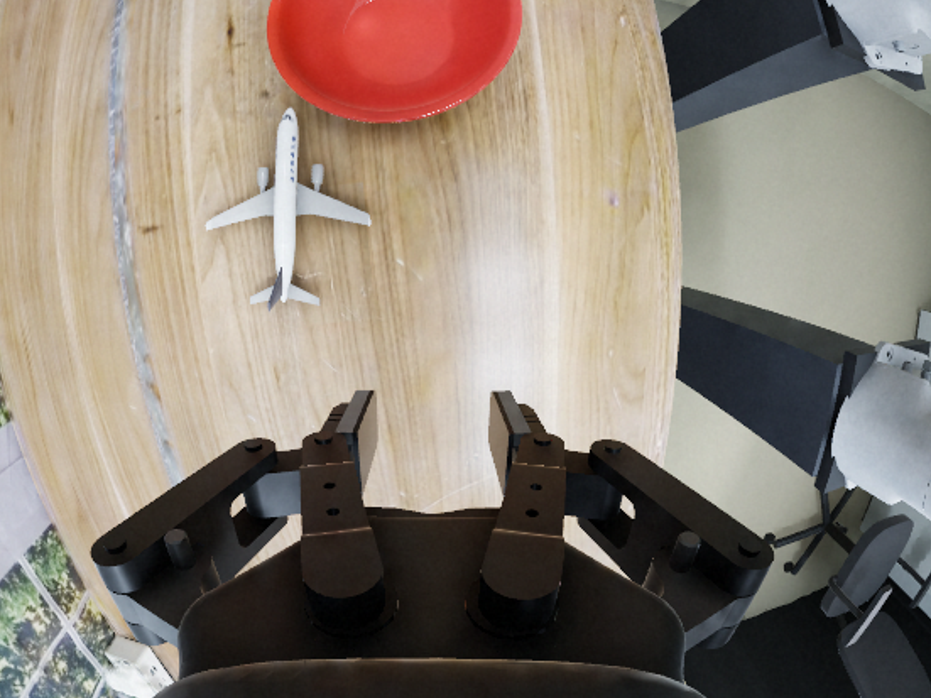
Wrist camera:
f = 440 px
(1) 9cm forward along the gripper axis — would that still leave it short of the red bowl at (406, 58)?
Solution: yes
(2) How far is the white toy airplane at (284, 205) from where the fingertips are?
Solution: 20.6cm
(3) Estimate the left/right move needed to align the gripper with the red bowl at (406, 58).
Solution: 2.0cm to the left
(4) Which would be closer to the fingertips, the point at (299, 313) or the point at (132, 169)?
Solution: the point at (299, 313)
(5) Please say distance from gripper finger tip until the point at (629, 266).
Solution: 23.6cm
